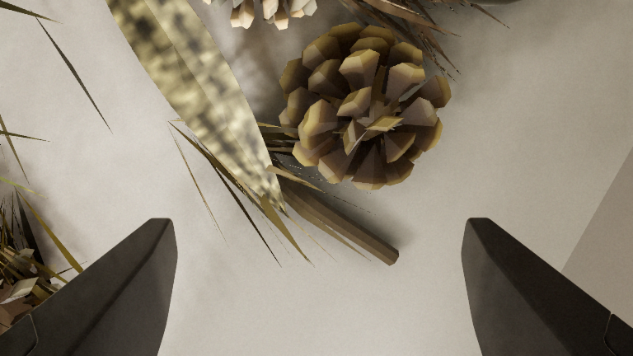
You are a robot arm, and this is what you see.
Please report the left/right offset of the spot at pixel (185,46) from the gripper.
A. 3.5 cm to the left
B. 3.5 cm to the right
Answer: A. 3.5 cm to the left
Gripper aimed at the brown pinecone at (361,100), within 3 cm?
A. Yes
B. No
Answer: A. Yes
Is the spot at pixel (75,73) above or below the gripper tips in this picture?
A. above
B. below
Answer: A. above
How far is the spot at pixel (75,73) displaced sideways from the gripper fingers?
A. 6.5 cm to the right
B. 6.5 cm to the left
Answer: B. 6.5 cm to the left
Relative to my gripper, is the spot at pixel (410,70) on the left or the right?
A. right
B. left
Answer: A. right
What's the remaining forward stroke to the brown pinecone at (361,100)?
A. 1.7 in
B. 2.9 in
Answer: A. 1.7 in
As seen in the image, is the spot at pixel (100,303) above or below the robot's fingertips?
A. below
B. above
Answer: A. below
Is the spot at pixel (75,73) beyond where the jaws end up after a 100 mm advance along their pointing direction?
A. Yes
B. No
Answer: B. No
